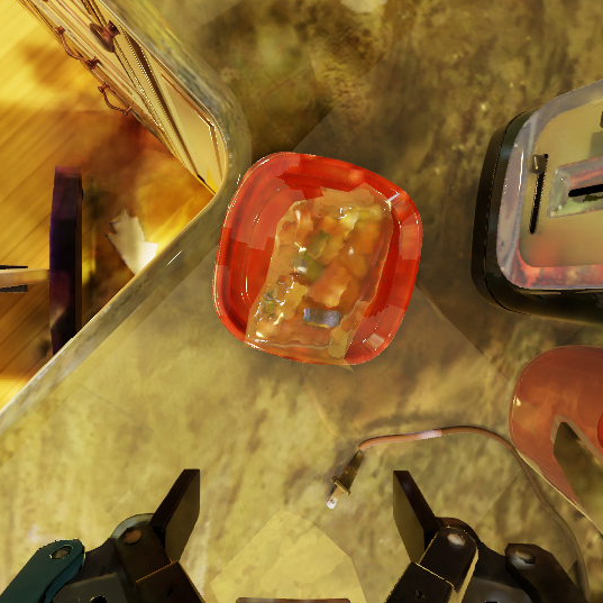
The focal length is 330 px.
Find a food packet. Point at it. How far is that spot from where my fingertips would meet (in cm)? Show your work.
Where the fingertips would meet: pixel (295, 475), depth ≈ 16.0 cm
Food packet: pixel (323, 294), depth ≈ 23.3 cm
Forward = object depth − fingertip depth = 23.3 − 16.0 = 7.3 cm
Right of the fingertips ≈ 2.0 cm
Down from the fingertips ≈ -8.4 cm
Straight-line distance = √(forward² + right² + down²) = √(7.3² + 2.0² + (-8.4)²) = 11.3 cm
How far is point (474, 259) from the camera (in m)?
0.276
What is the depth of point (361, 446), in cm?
27.4
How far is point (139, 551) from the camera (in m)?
0.097
